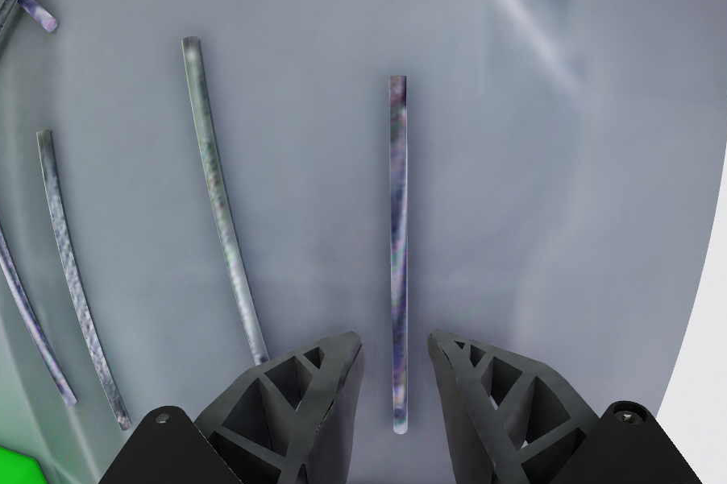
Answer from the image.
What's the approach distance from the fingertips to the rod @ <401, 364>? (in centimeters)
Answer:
1.0 cm
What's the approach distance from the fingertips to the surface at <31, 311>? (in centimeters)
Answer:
1.3 cm
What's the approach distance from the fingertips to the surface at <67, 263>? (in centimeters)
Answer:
1.0 cm
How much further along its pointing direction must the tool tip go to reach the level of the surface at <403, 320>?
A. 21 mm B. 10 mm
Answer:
B
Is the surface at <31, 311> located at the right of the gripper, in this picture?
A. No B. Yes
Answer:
A
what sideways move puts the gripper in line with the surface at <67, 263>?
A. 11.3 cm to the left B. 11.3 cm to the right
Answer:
A
